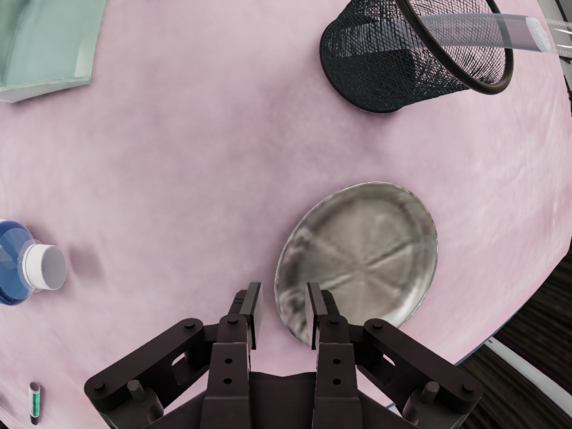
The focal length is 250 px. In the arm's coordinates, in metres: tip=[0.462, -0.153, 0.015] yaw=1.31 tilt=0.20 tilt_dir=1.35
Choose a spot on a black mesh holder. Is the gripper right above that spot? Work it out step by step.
Black mesh holder: at (352, 75)
Going straight down, the gripper lands at: (278, 286)
Error right in the picture ≈ 0.042 m
Error up in the picture ≈ 0.132 m
Picture right, in the arm's axes = (cos(yaw), sin(yaw)) = (cos(1.31), sin(1.31)) = (0.258, 0.966)
Picture up, in the arm's axes = (-sin(yaw), cos(yaw)) = (-0.966, 0.258)
Move = error right × picture right + error up × picture up = 0.042 × (0.258, 0.966) + 0.132 × (-0.966, 0.258) = (-0.117, 0.075) m
Goal = tip + move = (0.462, -0.153) + (-0.117, 0.075) = (0.345, -0.078) m
Distance to move = √((-0.117)² + 0.075²) = 0.139 m
Lined up (within 0.02 m)? 0.139 ≥ 0.02, so no
